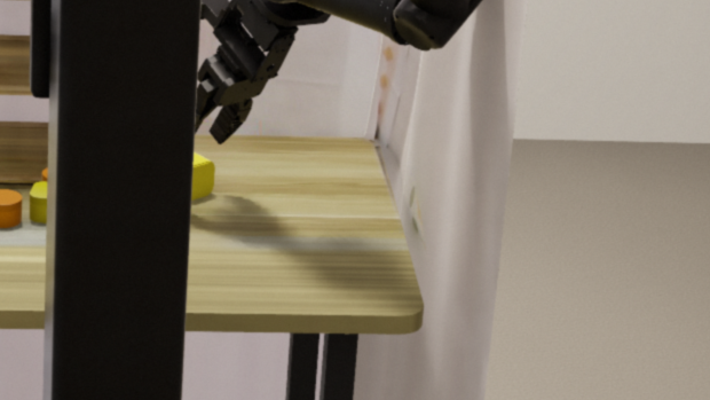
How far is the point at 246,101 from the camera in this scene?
3285 millimetres

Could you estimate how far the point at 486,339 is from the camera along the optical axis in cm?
301.3

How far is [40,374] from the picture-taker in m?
3.753

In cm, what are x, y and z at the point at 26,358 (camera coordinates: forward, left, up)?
(373.4, 51.4, -24.7)

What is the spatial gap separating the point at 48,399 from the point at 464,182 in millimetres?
656

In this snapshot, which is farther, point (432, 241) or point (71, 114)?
point (432, 241)

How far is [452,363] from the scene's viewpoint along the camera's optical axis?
125.16 inches

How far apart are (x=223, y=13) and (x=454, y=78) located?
31.9 cm

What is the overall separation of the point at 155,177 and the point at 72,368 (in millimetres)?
250

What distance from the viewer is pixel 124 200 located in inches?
102.59

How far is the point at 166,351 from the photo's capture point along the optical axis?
8.836ft

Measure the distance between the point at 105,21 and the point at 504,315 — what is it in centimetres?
233.2

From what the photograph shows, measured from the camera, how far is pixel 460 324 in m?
3.138

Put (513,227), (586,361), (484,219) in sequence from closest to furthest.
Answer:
(484,219)
(586,361)
(513,227)

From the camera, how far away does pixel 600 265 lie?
498.7 cm

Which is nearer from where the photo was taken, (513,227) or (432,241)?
(432,241)

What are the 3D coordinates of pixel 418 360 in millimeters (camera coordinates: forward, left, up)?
(3383, -90, -227)

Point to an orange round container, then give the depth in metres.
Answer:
[13,217], 3.219 metres
